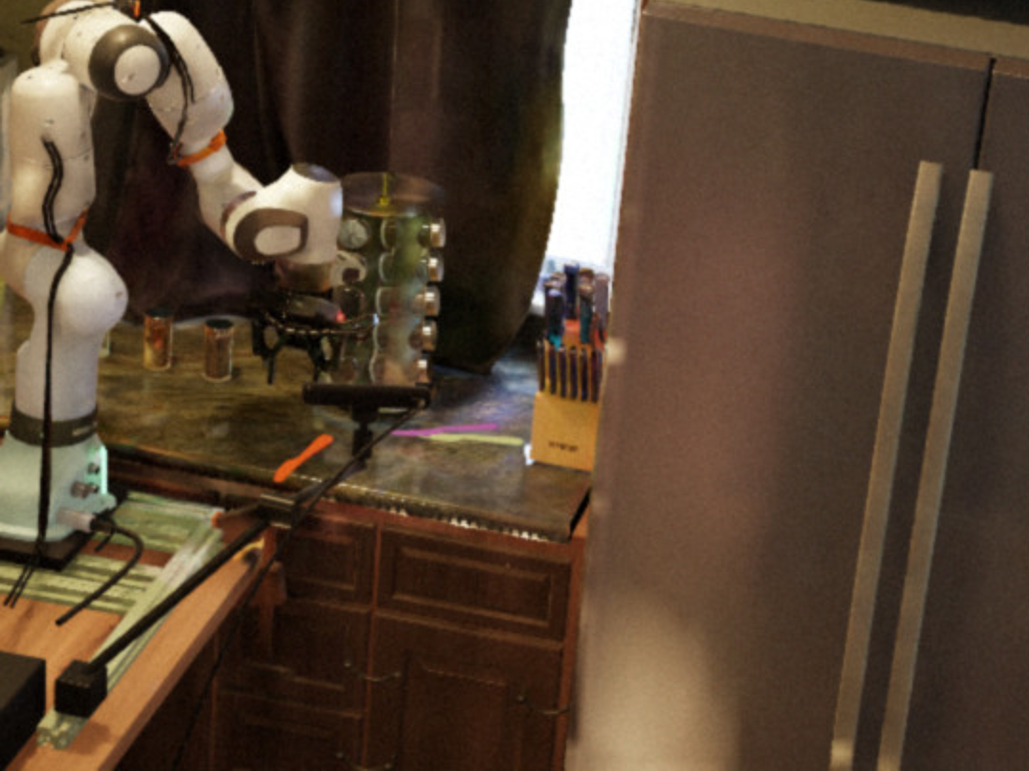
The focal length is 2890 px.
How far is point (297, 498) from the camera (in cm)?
364.7
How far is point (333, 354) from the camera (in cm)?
427.8
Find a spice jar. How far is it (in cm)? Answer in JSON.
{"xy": [155, 360], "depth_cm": 452.8}
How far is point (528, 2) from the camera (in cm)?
458.3
